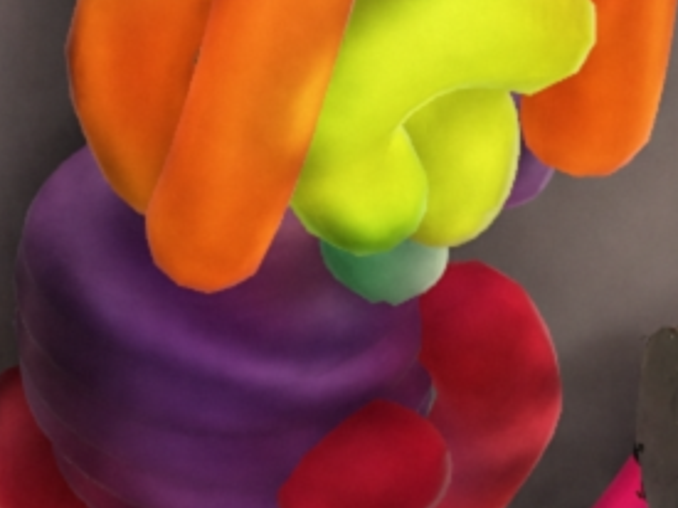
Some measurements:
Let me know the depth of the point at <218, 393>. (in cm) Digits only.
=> 12.8
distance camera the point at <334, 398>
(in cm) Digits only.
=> 12.9
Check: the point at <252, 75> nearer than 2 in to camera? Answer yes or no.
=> No
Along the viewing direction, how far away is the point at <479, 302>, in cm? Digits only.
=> 13.4
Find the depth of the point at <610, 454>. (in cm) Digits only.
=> 18.8
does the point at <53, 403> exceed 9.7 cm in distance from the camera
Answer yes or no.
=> Yes
